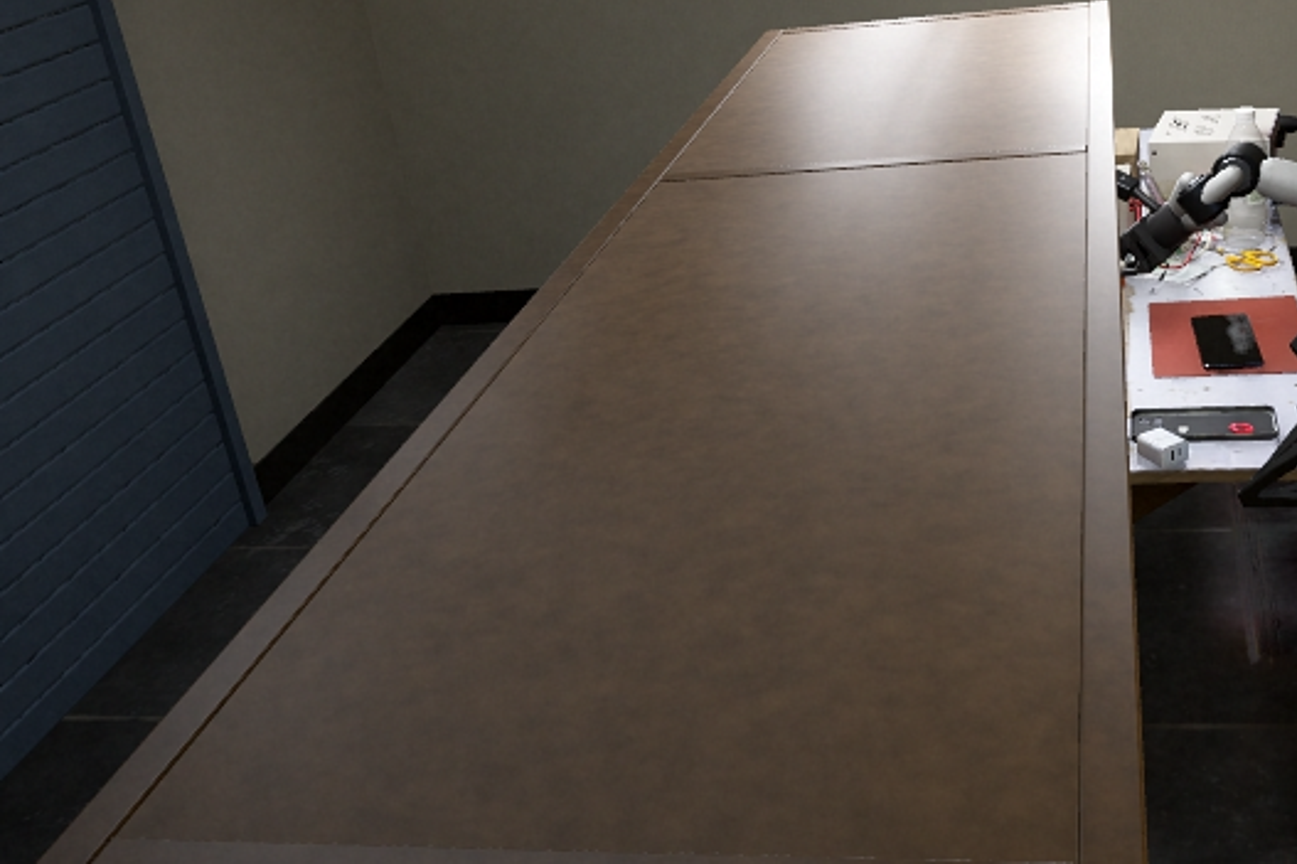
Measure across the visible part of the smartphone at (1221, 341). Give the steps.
True size ≈ 8.0 cm
Opposite edges: (1196, 344), (1257, 339)
Size in the image = sqrt((1257 - 1196)^2 + (344 - 339)^2) = 61 px
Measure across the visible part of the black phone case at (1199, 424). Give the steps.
True size ≈ 17.5 cm
Opposite edges: (1129, 426), (1276, 422)
Size in the image = sqrt((1276 - 1129)^2 + (426 - 422)^2) = 147 px
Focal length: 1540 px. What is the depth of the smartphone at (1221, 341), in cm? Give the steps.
Depth = focal length * true size / size in the image = 1540 * 8.0 / 61 = 202.0 cm
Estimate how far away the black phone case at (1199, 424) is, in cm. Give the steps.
Depth = focal length * true size / size in the image = 1540 * 17.5 / 147 = 183.3 cm
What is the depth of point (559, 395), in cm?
114.3
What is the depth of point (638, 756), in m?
0.73
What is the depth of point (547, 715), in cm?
77.2
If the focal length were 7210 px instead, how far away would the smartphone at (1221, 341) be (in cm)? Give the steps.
Depth = focal length * true size / size in the image = 7210 * 8.0 / 61 = 945.6 cm
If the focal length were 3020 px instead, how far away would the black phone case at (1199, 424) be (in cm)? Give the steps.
Depth = focal length * true size / size in the image = 3020 * 17.5 / 147 = 359.5 cm
